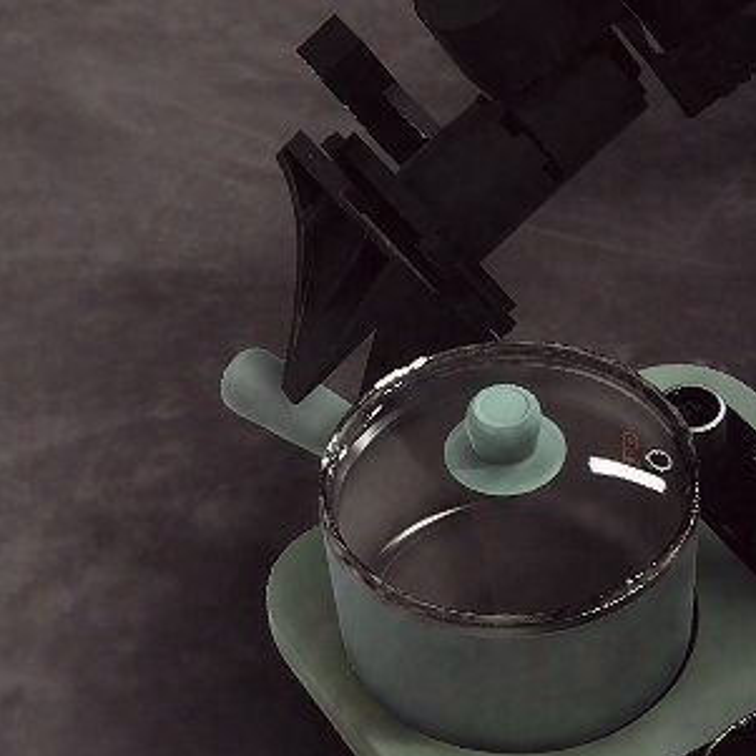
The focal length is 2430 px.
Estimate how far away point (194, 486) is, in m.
1.238
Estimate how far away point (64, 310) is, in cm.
134.5
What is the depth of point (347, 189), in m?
1.079
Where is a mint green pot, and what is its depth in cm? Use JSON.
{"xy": [438, 686], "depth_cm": 100.7}
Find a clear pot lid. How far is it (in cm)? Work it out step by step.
Pixel: (591, 445)
Edge pixels: (318, 482), (700, 482)
Apparent span = 700 - 318 = 382 px
Physical span ~ 15.6 cm
Distance from the camera = focal length * physical span / apparent span = 2430 * 15.6 / 382 = 99.2 cm
